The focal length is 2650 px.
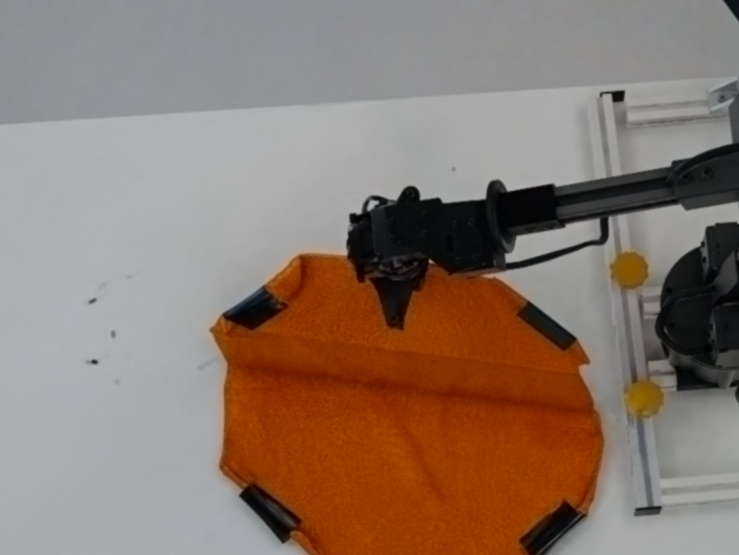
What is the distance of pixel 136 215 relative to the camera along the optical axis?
2120 millimetres

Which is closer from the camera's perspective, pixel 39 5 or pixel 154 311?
pixel 154 311

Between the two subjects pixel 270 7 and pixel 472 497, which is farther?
pixel 270 7

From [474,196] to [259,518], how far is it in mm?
312

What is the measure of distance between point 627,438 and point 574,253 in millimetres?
158

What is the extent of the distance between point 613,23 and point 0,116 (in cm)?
69.1

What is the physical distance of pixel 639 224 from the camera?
210.2 cm

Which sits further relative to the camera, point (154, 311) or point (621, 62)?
point (621, 62)

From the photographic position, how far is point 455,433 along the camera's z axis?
2047mm

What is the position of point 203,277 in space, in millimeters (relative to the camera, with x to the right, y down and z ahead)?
(-132, 0, 2101)

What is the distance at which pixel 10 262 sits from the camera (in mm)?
2110

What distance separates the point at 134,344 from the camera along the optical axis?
2.08 m

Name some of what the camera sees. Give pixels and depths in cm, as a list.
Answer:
- orange cloth (380, 421): 204.9 cm

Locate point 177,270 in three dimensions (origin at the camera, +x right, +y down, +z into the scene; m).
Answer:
(-0.153, -0.005, 2.103)

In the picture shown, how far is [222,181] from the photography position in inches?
83.72

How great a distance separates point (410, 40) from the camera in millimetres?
2956

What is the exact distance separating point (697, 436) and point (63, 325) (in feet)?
1.66

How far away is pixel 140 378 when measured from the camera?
2075 mm
